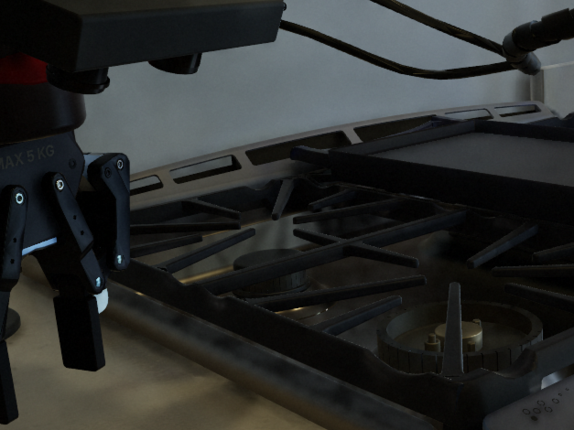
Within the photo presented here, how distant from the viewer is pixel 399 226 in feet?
2.562

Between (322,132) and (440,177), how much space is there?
274mm

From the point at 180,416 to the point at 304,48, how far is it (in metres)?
0.643

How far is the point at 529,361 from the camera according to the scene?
500 mm

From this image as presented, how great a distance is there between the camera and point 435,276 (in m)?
0.891

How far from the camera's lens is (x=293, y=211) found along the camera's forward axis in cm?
100.6

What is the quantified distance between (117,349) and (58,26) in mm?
404

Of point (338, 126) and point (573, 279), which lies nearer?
point (573, 279)

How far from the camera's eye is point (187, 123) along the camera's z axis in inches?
41.63

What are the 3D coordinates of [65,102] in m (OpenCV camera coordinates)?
(-0.093, -0.048, 0.416)

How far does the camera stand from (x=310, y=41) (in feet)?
3.735

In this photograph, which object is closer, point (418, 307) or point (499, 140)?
point (418, 307)

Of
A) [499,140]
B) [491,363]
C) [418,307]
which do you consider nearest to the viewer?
[491,363]

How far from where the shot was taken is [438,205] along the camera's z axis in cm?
85.7

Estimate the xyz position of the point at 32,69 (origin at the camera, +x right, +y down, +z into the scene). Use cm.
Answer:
(-10.3, -5.9, 40.1)

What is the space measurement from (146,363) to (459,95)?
0.756m

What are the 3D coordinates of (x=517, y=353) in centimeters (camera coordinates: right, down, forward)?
(15.1, 9.1, 62.2)

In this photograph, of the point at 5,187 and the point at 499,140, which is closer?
the point at 5,187

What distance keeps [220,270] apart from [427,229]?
9.38 inches

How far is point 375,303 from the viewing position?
605 mm

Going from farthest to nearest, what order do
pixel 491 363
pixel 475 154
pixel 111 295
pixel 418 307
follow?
pixel 475 154 > pixel 111 295 > pixel 418 307 > pixel 491 363

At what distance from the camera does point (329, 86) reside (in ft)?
3.818

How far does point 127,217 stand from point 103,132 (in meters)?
0.527
